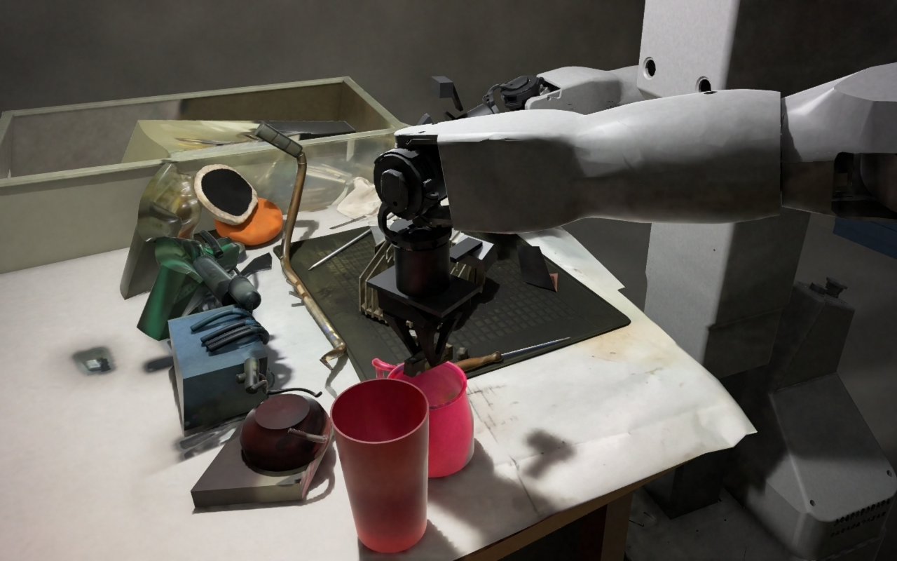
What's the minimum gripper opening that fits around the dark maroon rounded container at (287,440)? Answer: approx. 14.4 cm
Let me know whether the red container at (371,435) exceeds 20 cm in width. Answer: no
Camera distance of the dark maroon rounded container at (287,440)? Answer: approx. 81.8 cm
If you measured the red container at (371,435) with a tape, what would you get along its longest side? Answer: approx. 17.8 cm
